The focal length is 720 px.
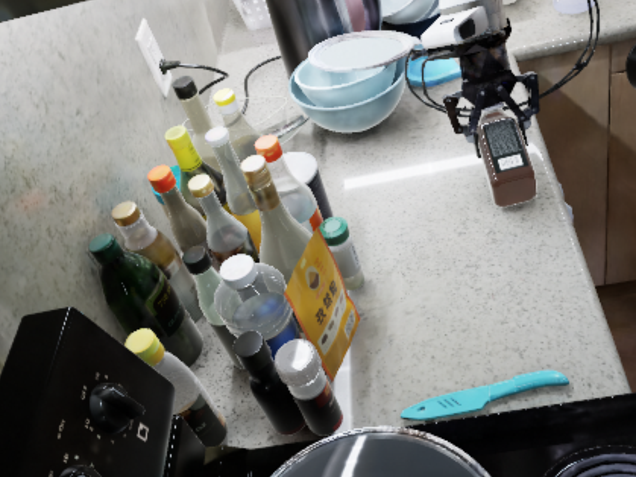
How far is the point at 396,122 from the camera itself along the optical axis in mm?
1283

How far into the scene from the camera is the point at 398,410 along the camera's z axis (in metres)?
0.866

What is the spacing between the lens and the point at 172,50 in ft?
4.387

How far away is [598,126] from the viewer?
1.493 m

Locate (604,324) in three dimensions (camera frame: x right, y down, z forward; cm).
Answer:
(35.7, 10.7, 87.9)

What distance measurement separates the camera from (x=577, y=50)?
137.1 cm

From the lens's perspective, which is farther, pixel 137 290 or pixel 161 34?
pixel 161 34

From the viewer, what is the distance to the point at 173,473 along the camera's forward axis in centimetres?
72.3

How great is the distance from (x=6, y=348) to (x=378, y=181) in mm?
656

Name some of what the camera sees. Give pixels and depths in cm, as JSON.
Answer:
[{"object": "bottle", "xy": [509, 158], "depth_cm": 102.2}]

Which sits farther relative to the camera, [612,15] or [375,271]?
[612,15]

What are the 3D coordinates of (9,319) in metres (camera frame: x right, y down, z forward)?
(-0.299, 0.079, 0.711)

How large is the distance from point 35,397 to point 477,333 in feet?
1.793

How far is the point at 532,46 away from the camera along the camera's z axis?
134.4 centimetres

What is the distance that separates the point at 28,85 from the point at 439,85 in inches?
29.62

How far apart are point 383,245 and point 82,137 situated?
0.444 metres

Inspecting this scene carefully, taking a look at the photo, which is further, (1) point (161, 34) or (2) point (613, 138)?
(2) point (613, 138)

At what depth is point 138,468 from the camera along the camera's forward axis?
0.638m
